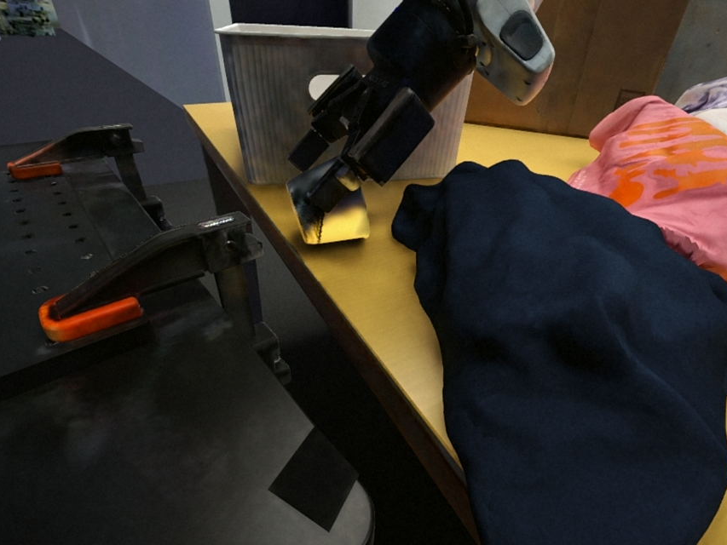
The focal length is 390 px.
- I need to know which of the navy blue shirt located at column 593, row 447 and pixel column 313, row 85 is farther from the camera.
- Pixel column 313, row 85 is deeper.
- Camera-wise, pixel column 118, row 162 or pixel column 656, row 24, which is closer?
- It's pixel column 118, row 162.
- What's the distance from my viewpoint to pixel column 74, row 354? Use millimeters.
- Close to 181 mm.
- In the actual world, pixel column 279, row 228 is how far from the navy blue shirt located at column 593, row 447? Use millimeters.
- Around 315 mm, point to point.
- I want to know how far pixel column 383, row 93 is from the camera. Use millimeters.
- The camera is 293 mm from pixel column 383, row 93.
